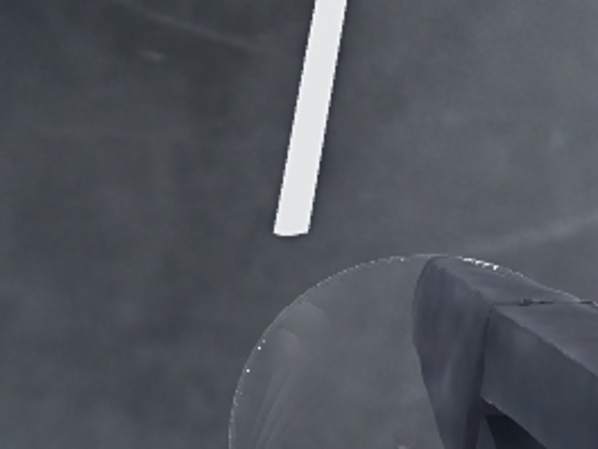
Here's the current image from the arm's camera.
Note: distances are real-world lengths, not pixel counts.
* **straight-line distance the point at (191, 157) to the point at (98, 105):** 3.0 centimetres
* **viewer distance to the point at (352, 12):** 39.3 centimetres
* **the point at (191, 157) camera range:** 36.0 centimetres
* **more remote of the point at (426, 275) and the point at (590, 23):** the point at (590, 23)
